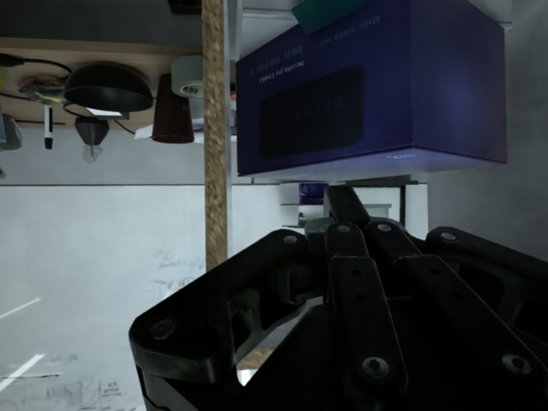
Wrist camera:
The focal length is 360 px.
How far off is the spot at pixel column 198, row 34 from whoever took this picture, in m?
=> 1.316 m
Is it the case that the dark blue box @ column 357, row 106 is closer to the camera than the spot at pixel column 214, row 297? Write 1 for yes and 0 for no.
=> 0
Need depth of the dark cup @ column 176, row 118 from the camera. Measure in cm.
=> 74.3 cm
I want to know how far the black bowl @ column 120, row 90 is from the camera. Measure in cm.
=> 80.9 cm
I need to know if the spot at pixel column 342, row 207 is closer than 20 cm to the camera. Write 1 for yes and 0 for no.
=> 1
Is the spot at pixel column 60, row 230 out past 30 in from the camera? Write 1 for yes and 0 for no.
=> 1
